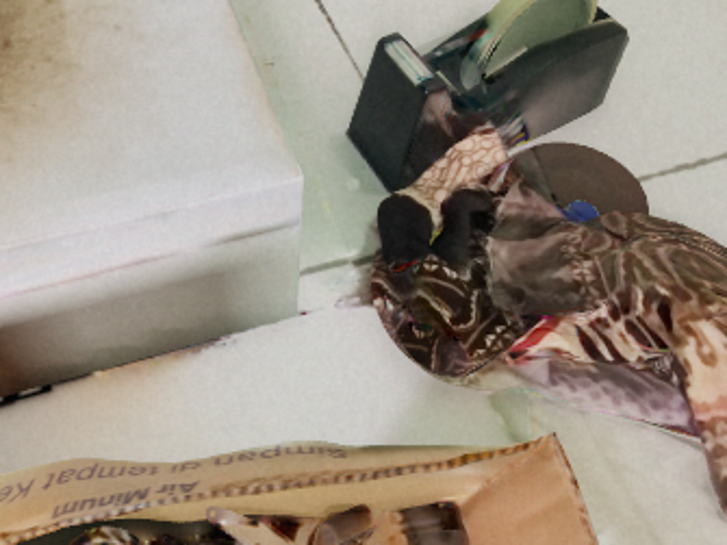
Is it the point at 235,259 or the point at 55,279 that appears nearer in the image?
the point at 55,279

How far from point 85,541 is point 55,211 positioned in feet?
0.401

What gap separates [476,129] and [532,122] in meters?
0.049

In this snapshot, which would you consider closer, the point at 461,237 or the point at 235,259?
the point at 235,259

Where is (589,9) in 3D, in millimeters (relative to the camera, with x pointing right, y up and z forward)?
(130, 154, 375)

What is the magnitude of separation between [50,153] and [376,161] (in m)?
0.205

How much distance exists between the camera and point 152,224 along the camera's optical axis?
223 mm

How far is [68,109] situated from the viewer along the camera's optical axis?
24.0 cm

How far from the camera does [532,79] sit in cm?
36.3

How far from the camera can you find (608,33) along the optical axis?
0.377 m

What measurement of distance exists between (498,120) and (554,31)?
6.6 cm

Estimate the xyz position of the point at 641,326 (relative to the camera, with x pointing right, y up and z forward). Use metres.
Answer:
(0.127, -0.024, 0.312)

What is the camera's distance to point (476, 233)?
34.4cm

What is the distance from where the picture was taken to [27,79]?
0.809ft

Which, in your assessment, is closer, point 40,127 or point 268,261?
point 40,127

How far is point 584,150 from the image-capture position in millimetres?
412

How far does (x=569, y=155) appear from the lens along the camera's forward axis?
408mm
